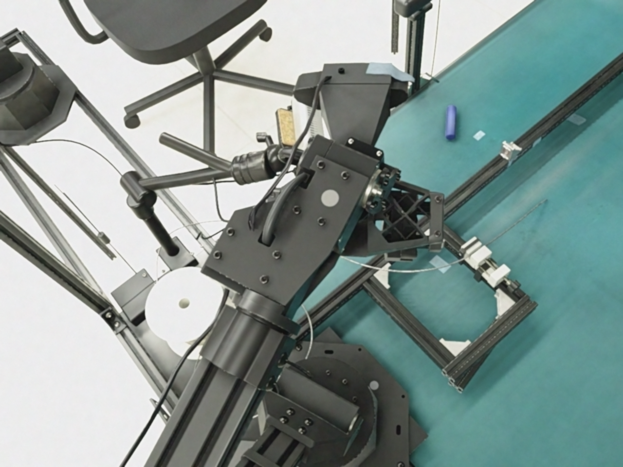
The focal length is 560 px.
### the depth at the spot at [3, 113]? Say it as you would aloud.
Ninety-four centimetres

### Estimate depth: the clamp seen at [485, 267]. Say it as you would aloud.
Seventy-four centimetres

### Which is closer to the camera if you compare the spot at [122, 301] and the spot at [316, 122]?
The spot at [316, 122]

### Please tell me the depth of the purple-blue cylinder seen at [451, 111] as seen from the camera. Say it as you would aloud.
Ninety centimetres

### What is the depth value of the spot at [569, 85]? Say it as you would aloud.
Ninety-two centimetres

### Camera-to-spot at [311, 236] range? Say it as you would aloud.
Thirty-three centimetres

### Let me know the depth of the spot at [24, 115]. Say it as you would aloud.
Ninety-six centimetres

